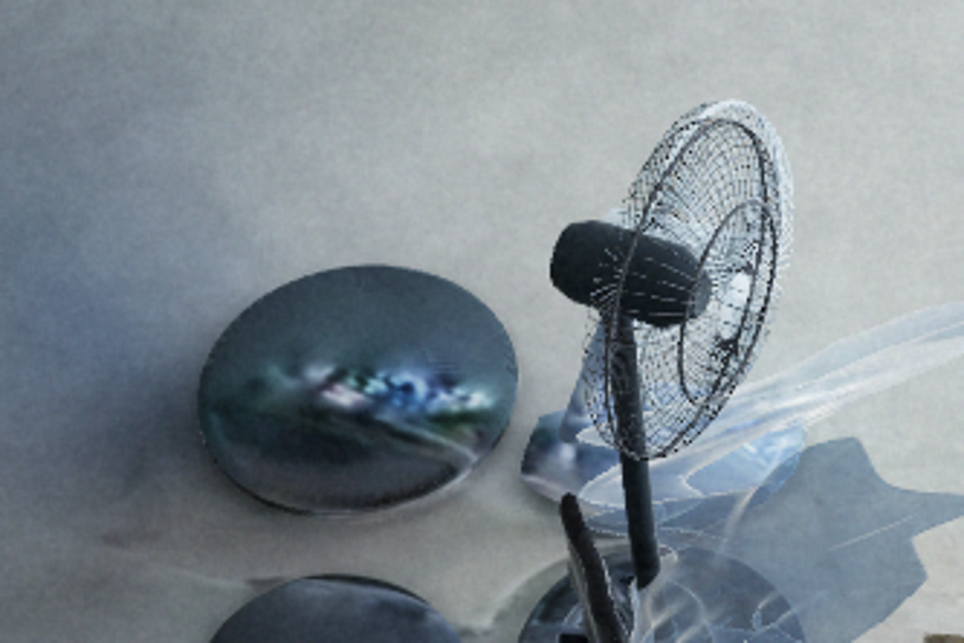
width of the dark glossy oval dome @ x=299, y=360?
0.47 m

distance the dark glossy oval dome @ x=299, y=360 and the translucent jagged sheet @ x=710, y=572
0.92 m

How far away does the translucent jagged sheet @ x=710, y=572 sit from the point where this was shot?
4.46 m

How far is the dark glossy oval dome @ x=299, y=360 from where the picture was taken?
5.10 m

